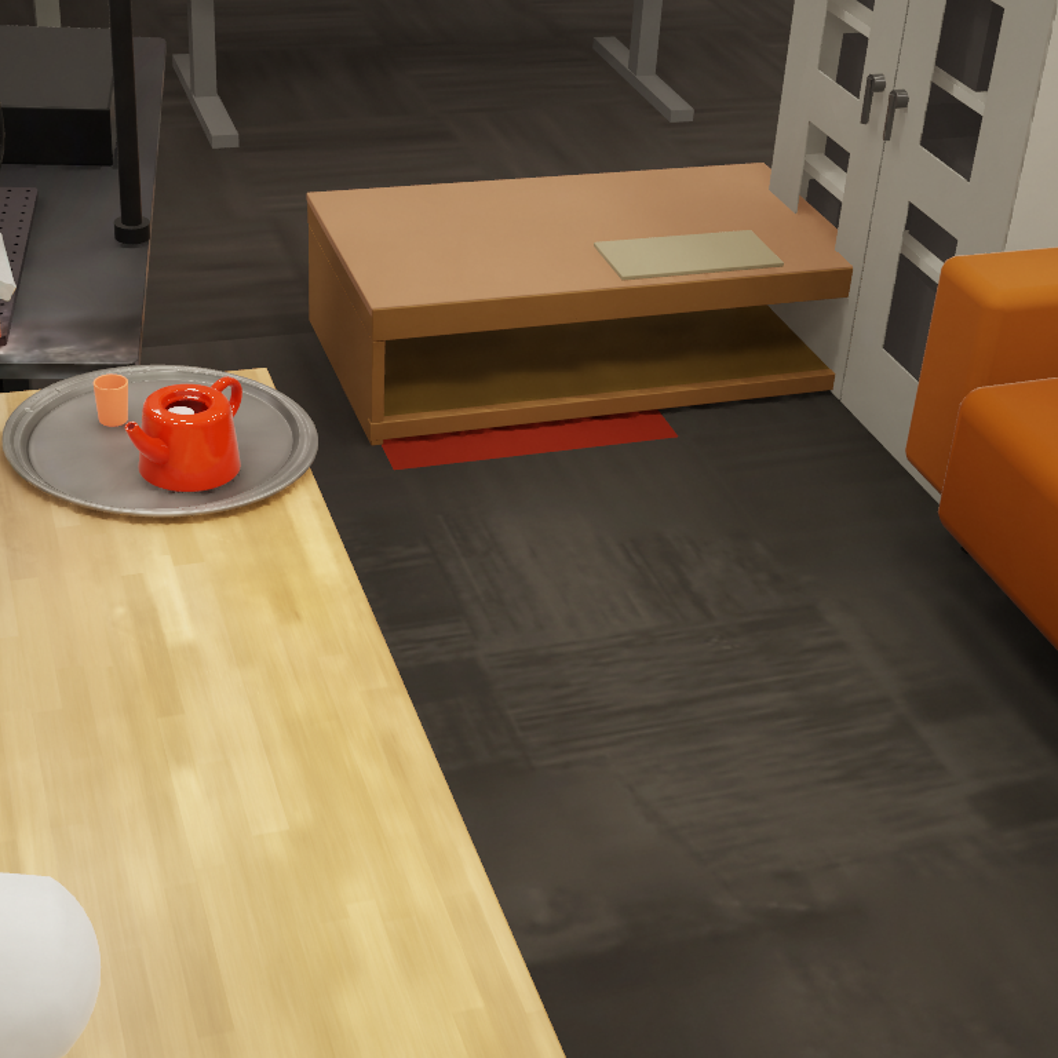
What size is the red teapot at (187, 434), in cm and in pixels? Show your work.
Physical size ≈ 12.4 cm
Edges: (179, 384), (197, 491)
Size in the image = √((197 - 179)² + (491 - 384)²) = 109 px
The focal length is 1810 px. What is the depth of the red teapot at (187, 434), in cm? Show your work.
Depth = focal length × physical size / size in the image = 1810 × 12.4 / 109 = 205.9 cm
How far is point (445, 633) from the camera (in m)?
3.037
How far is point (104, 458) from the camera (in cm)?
201.8
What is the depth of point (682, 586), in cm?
320.4
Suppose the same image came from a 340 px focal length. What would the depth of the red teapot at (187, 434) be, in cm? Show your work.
Depth = focal length × physical size / size in the image = 340 × 12.4 / 109 = 38.7 cm
